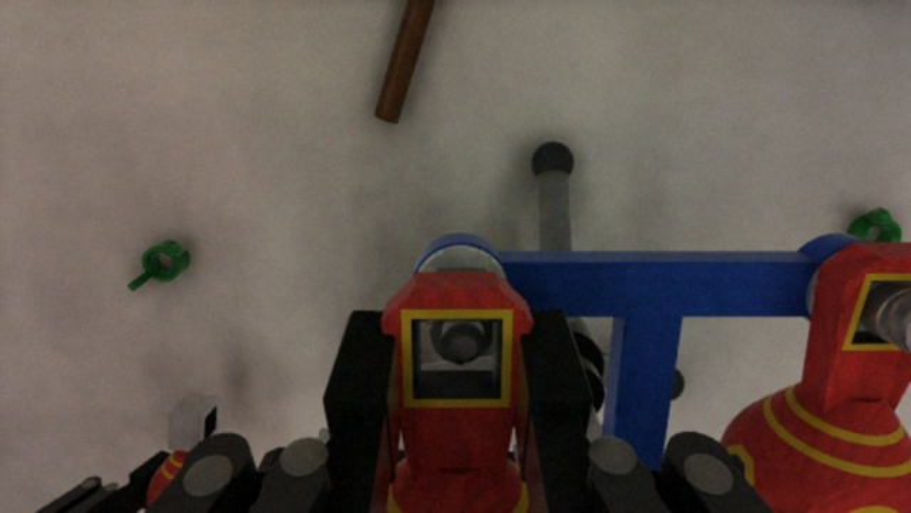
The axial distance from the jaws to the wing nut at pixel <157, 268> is 15 centimetres.
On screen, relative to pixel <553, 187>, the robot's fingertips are lower.
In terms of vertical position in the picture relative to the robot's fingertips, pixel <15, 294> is further up.
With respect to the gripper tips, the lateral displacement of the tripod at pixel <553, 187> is 4 centimetres right.
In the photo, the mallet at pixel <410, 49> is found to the left of the gripper.
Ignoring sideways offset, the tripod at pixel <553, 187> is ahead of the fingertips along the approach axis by 14 centimetres.
